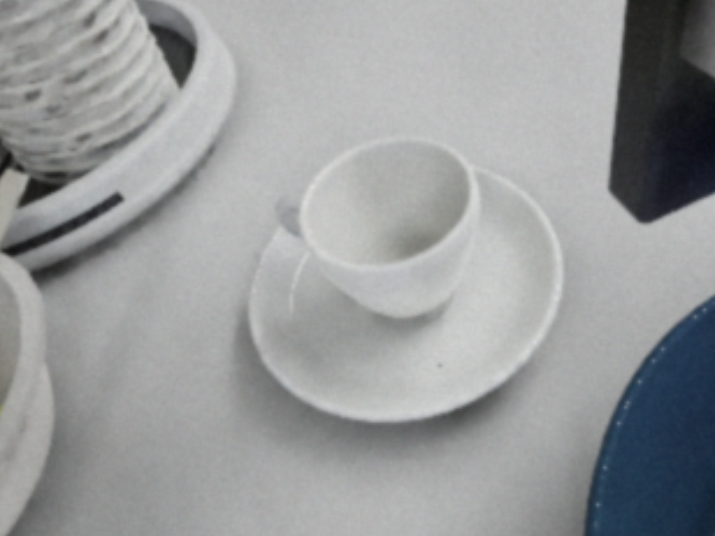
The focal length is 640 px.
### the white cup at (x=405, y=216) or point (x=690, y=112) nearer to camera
point (x=690, y=112)

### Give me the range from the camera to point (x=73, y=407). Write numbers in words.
twenty-seven centimetres

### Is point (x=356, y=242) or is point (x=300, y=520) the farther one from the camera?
point (x=356, y=242)

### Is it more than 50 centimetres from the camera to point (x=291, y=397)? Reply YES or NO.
NO

